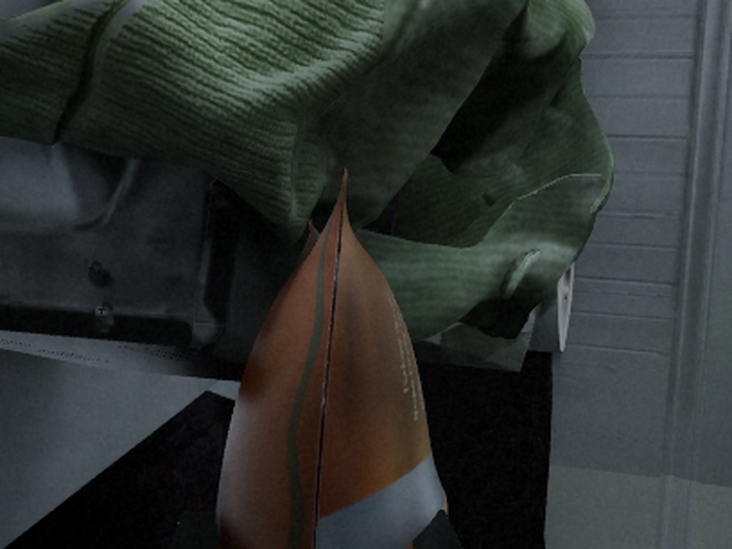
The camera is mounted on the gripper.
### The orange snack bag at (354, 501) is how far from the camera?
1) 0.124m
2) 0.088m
1)

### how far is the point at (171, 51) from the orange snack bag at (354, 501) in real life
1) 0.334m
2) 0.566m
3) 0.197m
3)

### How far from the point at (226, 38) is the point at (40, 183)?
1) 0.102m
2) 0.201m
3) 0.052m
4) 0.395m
1)

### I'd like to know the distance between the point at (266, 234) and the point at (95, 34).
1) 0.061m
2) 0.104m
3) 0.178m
2)

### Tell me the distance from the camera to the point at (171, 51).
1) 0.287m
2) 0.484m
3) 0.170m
1)

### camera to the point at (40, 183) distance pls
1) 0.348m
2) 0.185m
1)

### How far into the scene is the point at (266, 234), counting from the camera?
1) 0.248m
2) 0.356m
2)

